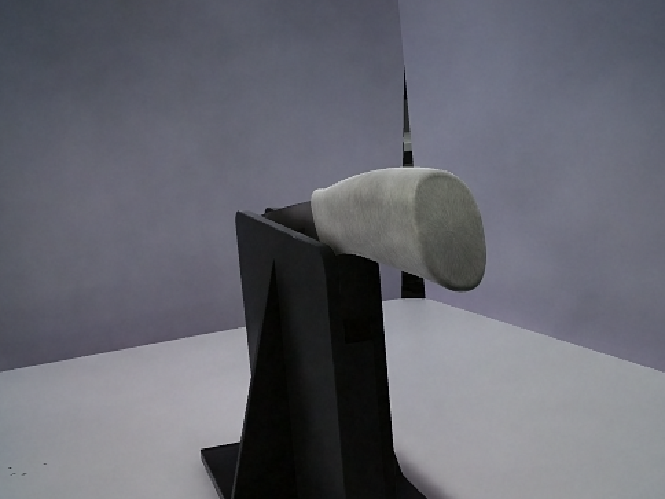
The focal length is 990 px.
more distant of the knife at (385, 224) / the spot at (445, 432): spot at (445, 432)
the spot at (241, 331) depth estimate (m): 0.763
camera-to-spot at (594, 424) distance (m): 0.499
